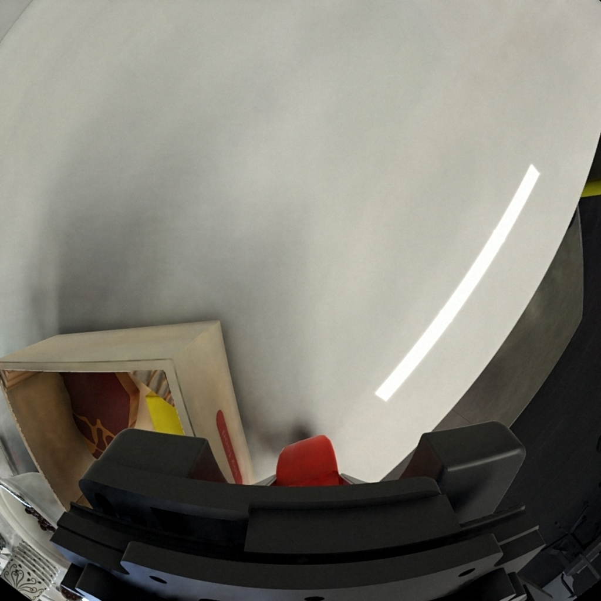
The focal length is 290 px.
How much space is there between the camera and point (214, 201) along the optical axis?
0.479 feet

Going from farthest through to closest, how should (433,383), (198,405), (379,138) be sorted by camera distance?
1. (433,383)
2. (379,138)
3. (198,405)

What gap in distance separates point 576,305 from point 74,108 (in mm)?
1769

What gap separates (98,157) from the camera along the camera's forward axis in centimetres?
14.1

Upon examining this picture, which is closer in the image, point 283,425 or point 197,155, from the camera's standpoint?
point 197,155

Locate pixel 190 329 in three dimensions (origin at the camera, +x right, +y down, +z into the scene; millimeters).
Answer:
(-54, 14, 138)

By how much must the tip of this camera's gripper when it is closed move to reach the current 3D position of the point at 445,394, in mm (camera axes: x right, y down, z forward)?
(87, -38, 23)

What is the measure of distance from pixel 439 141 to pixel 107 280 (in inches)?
8.39

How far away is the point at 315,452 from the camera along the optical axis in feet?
0.444

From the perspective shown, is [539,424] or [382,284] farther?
[539,424]

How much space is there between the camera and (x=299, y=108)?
0.137 meters

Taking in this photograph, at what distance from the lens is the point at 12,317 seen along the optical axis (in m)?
0.160

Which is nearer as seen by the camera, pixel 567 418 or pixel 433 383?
pixel 433 383

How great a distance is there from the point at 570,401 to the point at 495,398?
2.140ft

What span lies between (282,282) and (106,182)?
5.02 inches

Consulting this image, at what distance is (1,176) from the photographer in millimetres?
141

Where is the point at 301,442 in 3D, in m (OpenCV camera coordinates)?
(0.000, 0.079, 0.151)

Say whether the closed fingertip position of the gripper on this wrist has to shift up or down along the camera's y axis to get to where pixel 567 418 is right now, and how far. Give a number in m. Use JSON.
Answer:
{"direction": "down", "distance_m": 0.593}

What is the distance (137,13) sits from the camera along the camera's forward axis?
12.0cm

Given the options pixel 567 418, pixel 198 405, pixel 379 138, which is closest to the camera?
pixel 198 405

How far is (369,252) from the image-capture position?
0.149 metres

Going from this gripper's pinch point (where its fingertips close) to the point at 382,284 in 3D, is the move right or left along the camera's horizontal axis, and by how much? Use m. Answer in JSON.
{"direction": "right", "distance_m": 0.040}

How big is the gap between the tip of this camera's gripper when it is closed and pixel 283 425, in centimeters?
3.8

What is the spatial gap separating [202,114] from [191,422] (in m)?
0.157

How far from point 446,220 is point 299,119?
0.097 metres

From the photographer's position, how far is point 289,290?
0.153 metres

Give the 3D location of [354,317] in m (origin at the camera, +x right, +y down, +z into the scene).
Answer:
(0.029, 0.009, 0.155)
